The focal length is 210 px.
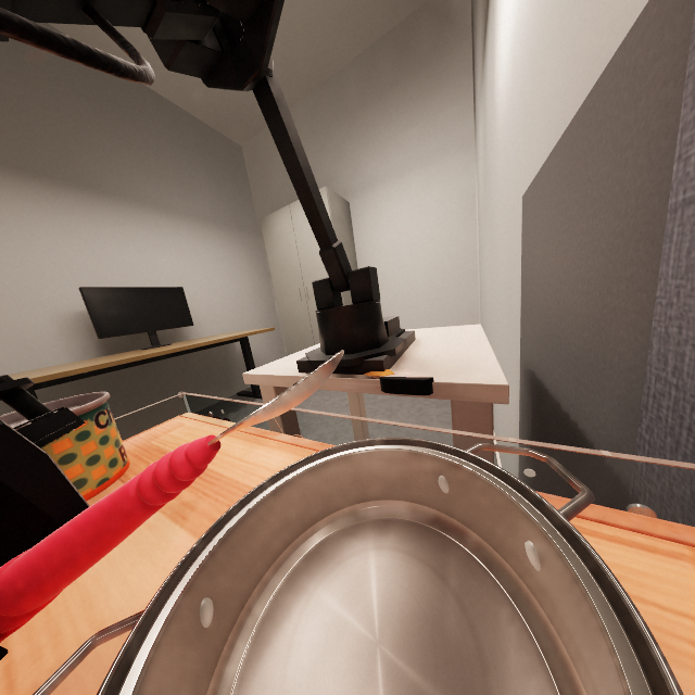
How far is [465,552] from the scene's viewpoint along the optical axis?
75 millimetres

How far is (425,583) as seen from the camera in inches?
2.69

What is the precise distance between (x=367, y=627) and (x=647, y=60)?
354 millimetres

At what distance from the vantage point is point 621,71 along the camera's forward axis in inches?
6.69

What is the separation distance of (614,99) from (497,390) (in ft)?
0.866

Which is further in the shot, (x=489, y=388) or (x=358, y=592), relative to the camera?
(x=489, y=388)

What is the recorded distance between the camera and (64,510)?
73 millimetres

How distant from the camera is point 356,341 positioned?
29.0 centimetres

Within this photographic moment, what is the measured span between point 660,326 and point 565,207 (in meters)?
0.217

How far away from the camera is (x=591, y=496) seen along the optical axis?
5.9 cm

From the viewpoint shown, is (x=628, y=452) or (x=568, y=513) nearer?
(x=568, y=513)

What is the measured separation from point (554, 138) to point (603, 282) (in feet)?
0.945

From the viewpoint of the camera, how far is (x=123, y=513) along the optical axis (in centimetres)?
6.1

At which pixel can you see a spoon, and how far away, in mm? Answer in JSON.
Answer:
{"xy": [139, 498], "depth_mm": 63}

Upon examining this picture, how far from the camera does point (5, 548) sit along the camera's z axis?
0.069 meters

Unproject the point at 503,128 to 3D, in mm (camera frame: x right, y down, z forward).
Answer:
(495, -695, 675)

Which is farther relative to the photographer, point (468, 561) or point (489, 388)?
point (489, 388)

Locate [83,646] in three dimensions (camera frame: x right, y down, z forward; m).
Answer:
(-0.063, 0.071, 0.051)
